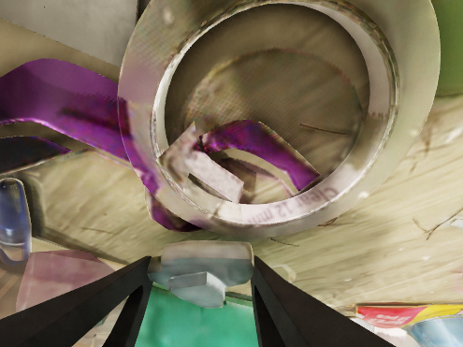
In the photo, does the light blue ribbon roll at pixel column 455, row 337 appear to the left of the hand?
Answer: no
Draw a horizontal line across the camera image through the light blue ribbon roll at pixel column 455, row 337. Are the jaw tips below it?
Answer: no
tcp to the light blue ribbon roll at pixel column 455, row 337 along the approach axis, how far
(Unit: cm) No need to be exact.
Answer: 4 cm
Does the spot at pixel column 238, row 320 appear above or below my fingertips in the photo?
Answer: below
